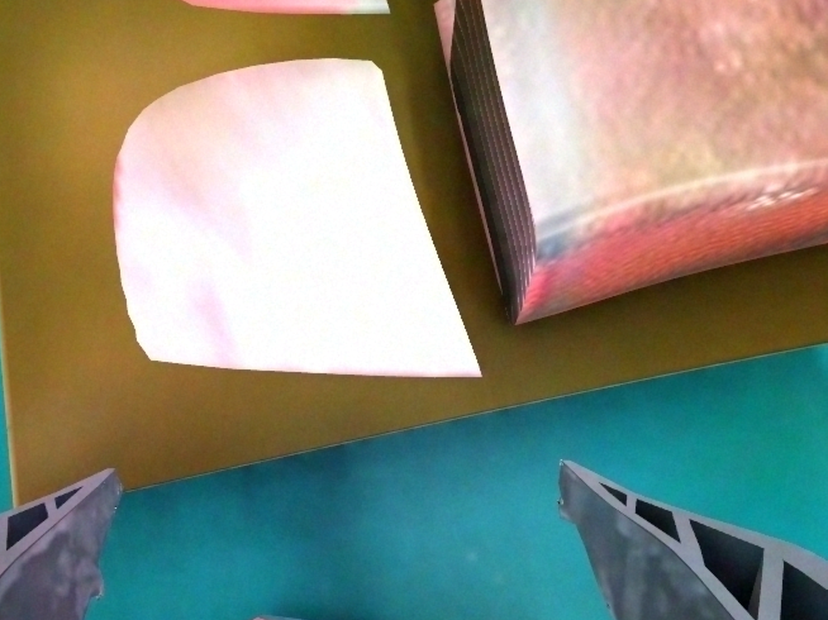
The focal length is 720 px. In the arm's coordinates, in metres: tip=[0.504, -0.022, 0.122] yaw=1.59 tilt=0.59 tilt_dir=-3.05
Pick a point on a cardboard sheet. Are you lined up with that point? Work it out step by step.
Cardboard sheet: at (61, 51)
Where the gripper would land: (356, 520)
Gap right in the picture ≈ -0.116 m
Gap up in the picture ≈ 0.189 m
Picture right, in the arm's axes = (cos(yaw), sin(yaw)) = (cos(1.59), sin(1.59)) = (-0.019, 1.000)
Picture up, in the arm's axes = (-sin(yaw), cos(yaw)) = (-1.000, -0.019)
Move = gap right · picture right + gap up · picture up = -0.116 · (-0.019, 1.000) + 0.189 · (-1.000, -0.019) = (-0.187, -0.120) m
Target = tip + move = (0.504, -0.022) + (-0.187, -0.120) = (0.317, -0.142) m
Length of the move = √((-0.187)² + (-0.120)²) = 0.222 m
Lined up (within 0.02 m)? 0.222 ≥ 0.02, so no
